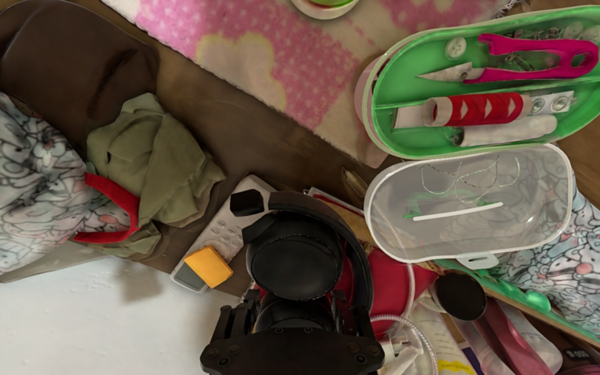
**Question:** Find the true width of the red thread spool at <492, 104>. Roughly is fine.
**Answer:** 0.02 m

**Question:** Which of the olive green cloth at <171, 181> and the pink thread snips at <586, 47> is the camera farther from?
**Answer:** The olive green cloth

**Question:** How much distance separates the camera from the red thread spool at <492, 104>? Roughly is fine.
**Answer:** 0.12 m

